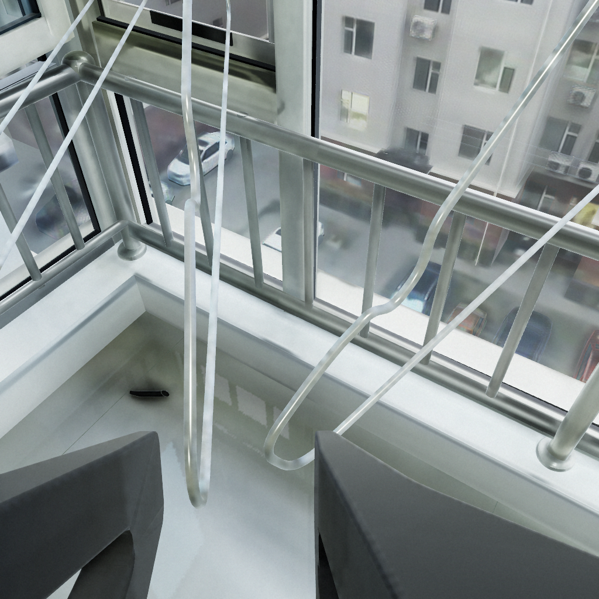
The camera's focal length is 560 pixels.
Which one is deeper in the image, the silvery wire hanger at pixel (81, 116) or the metal balcony railing at pixel (359, 164)? Answer: metal balcony railing
Estimate the real-world distance between the silvery wire hanger at pixel (81, 116) and the metal balcony railing at pixel (359, 164). (Unit: millimeters) Number only. Answer: 604
Which has more distance from the camera: the point at (316, 311) or the point at (119, 548)? Answer: point at (316, 311)
